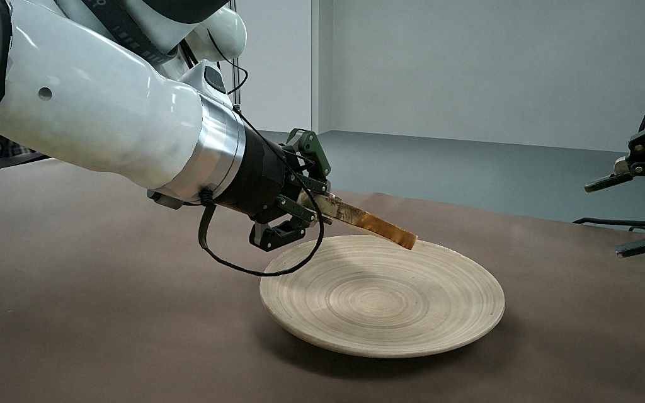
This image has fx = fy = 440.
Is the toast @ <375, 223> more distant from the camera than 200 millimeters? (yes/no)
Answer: Yes.
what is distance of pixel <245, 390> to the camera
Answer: Roughly 440 millimeters.
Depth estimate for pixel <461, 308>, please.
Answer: Roughly 537 millimeters.
